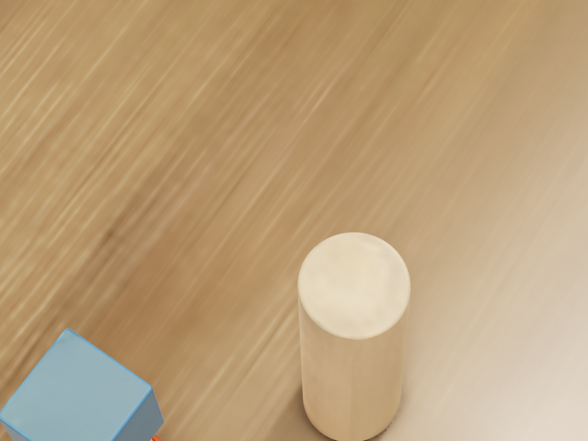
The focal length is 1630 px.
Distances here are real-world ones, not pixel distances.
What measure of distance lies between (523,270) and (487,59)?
0.077 metres

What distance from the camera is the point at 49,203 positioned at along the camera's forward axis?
1.745ft

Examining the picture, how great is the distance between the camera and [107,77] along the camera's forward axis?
1.805ft

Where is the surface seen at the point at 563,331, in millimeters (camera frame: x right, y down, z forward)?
(84, 35, 508)

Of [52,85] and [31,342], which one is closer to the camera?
[31,342]

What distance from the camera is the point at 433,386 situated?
0.502 meters

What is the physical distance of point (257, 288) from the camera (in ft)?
1.698

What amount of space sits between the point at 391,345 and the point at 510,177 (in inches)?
4.75

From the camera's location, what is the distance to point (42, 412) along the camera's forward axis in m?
0.400

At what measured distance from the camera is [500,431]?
49.6 centimetres

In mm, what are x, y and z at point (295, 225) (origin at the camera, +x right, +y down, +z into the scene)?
(1, 2, 526)

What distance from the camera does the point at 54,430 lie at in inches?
15.68

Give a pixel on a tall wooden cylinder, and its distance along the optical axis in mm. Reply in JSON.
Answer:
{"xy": [342, 382], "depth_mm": 446}

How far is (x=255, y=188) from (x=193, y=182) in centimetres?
2.1

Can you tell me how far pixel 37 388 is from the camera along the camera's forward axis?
1.321 ft

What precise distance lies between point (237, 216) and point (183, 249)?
0.81 inches
